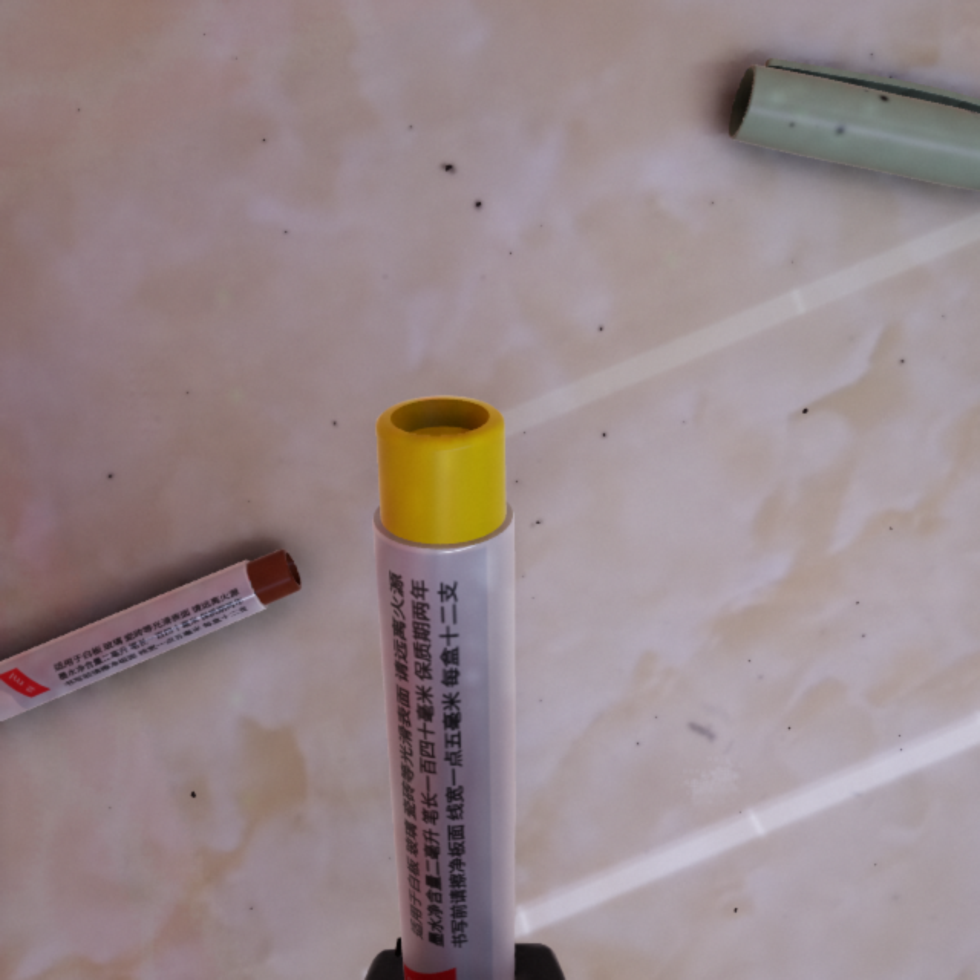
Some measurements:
How far is the light green pen cap at (780, 117) in front of your fingers, counting only the gripper's forward direction (cm)? Answer in JSON.
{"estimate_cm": 11.1}
Is the light green pen cap at (780, 117) found on the right side of the jaws from the camera's view? Answer in JSON.
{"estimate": true}
Looking at this wrist-camera photo, should the end effector go up or down to be pointed right at the light green pen cap at (780, 117)? Answer in JSON.
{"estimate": "up"}
